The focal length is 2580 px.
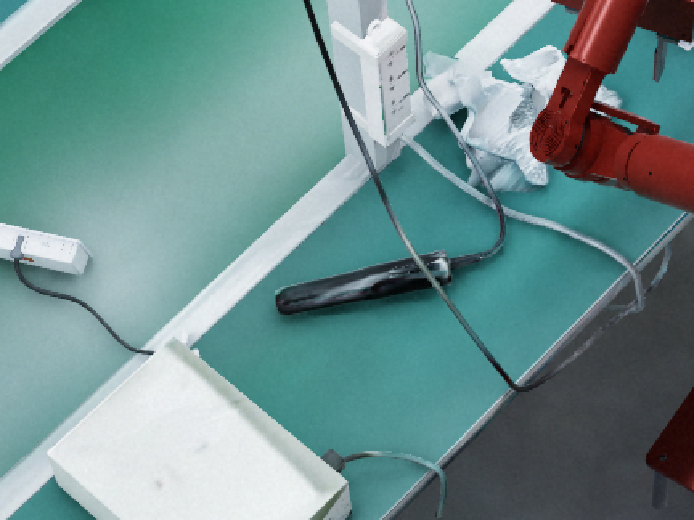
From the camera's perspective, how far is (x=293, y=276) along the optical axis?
2.88m

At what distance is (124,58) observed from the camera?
120.79 inches

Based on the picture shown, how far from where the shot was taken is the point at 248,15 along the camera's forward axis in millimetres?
3087

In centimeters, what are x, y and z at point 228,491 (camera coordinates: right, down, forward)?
(-12.2, 23.9, 267.0)

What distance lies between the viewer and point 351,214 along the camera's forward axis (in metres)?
2.92

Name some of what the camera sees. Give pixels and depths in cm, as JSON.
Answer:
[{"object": "off-white box", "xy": [138, 471], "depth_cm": 269.0}]

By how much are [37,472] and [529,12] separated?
0.80 metres

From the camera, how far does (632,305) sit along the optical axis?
2.90 m

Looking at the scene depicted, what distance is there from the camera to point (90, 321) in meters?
2.89

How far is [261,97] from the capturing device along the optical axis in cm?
302.4

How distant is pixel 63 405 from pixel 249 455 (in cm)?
25.9

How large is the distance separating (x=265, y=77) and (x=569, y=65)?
0.50m

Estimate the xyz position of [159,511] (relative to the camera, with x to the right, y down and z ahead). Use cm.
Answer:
(-19.2, 25.8, 266.4)

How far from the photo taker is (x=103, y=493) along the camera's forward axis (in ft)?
8.79
